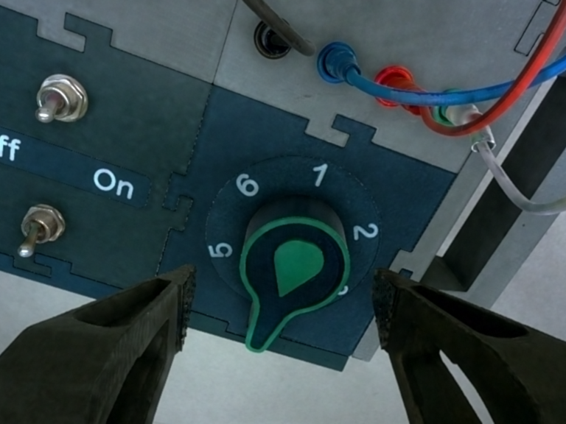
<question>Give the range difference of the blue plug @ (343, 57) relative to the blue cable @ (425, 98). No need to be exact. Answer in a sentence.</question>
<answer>Along the optical axis, the blue plug @ (343, 57) lies beyond the blue cable @ (425, 98) by 4 centimeters.</answer>
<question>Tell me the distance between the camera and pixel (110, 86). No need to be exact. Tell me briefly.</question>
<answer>From the lens, pixel (110, 86) is about 15 centimeters away.</answer>
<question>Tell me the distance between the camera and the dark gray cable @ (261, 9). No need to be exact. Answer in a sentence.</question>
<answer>The dark gray cable @ (261, 9) has a depth from the camera of 7 centimeters.</answer>
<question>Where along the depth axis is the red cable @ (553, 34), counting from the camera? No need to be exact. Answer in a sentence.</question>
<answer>From the lens, the red cable @ (553, 34) is about 7 centimeters away.</answer>
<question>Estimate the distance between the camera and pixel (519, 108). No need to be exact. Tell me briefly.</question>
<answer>The depth of pixel (519, 108) is 15 centimeters.</answer>
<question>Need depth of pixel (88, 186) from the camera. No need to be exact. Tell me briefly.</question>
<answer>The picture puts pixel (88, 186) at a depth of 16 centimeters.</answer>
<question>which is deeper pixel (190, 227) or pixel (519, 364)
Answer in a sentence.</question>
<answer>Comparing pixel (519, 364) and pixel (190, 227), the more distant object is pixel (190, 227).</answer>
